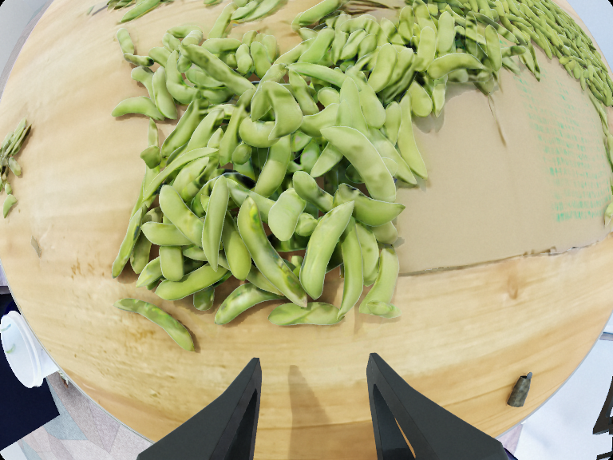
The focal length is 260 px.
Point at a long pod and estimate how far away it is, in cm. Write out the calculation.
Location: (298, 295)
Opposite edges: (241, 206), (294, 303)
Span in the image = sqrt((294 - 241)^2 + (303 - 206)^2) = 111 px
True span: about 5.8 cm
Distance from the camera = focal length * true span / span in the image = 260 * 5.8 / 111 = 13.6 cm
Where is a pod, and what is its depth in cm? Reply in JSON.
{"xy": [352, 271], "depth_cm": 12.5}
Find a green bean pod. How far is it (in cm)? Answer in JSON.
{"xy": [308, 313], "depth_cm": 14.6}
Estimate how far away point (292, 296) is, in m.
0.134
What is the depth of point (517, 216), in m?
0.154
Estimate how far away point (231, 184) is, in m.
0.124
